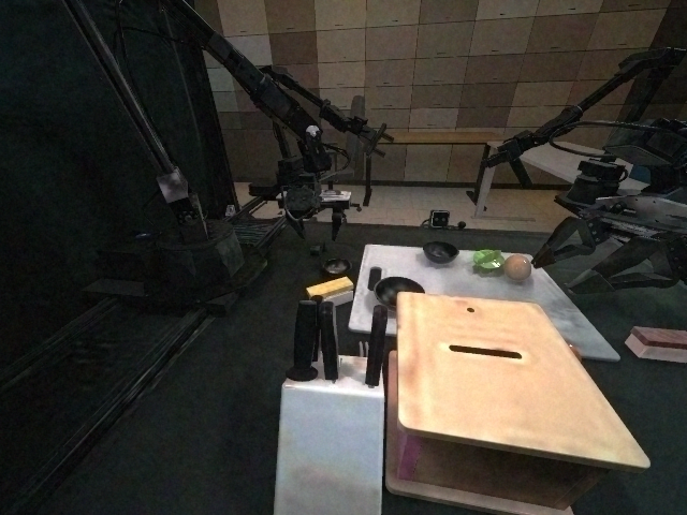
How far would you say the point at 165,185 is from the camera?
14.98 inches

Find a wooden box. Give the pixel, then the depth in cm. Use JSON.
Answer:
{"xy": [492, 442], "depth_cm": 16.7}

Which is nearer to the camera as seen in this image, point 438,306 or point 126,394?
point 438,306

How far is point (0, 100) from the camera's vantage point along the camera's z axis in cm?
38.3

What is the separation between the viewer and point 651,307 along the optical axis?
0.43 m

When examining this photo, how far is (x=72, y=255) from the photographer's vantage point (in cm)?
46.2

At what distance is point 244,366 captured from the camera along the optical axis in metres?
0.35

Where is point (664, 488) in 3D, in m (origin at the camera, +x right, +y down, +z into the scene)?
(0.285, 0.205, 0.230)

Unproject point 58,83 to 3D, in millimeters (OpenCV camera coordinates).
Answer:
(-466, -285, 425)

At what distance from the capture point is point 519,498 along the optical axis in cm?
21.3

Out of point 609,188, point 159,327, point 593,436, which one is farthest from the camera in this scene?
point 609,188

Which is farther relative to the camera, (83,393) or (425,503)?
(83,393)

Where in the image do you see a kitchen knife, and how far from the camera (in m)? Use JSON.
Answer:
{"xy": [327, 327], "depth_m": 0.184}

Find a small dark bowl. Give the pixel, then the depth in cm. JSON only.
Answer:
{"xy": [338, 267], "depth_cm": 54.2}

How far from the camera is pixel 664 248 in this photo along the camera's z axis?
0.24m

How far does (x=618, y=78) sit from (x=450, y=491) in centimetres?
96.2

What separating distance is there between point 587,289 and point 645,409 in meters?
0.15

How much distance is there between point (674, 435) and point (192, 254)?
62.7 cm

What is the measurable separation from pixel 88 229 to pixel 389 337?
57.7 cm

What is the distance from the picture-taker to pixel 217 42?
13.63 inches
